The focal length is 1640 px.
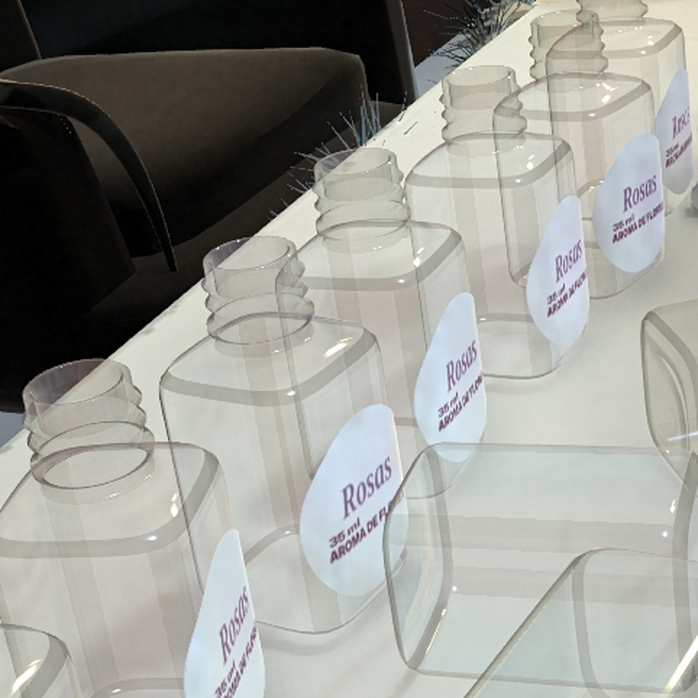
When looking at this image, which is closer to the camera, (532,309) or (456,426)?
(456,426)

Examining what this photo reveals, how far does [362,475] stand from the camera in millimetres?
252

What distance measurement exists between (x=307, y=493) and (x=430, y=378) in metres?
0.04

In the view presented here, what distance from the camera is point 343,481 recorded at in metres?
0.25

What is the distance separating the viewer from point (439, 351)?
0.28 metres

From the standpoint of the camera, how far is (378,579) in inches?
10.23

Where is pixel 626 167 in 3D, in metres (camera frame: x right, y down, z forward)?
(0.058, -0.038, 0.348)

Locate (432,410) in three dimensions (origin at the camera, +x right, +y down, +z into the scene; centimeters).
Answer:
(1.4, 1.1, 28.1)

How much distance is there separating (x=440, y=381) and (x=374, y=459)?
0.03 metres

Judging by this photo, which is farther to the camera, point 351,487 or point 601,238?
point 601,238

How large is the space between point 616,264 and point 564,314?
0.107ft

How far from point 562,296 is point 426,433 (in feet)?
0.18

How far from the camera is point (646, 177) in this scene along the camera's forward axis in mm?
355

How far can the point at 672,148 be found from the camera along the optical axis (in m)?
0.39

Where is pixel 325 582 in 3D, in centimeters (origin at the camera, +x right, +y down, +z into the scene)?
(-0.4, 3.6, 25.0)

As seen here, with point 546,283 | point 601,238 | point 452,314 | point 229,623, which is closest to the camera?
point 229,623

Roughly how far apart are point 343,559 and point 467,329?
57mm

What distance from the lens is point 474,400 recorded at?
0.29 meters

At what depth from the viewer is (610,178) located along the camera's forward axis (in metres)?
0.34

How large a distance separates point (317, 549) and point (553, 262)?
0.316ft

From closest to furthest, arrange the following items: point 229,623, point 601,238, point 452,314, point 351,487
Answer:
point 229,623 < point 351,487 < point 452,314 < point 601,238

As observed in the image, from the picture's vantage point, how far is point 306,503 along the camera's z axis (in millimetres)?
244

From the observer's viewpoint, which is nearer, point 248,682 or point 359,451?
point 248,682
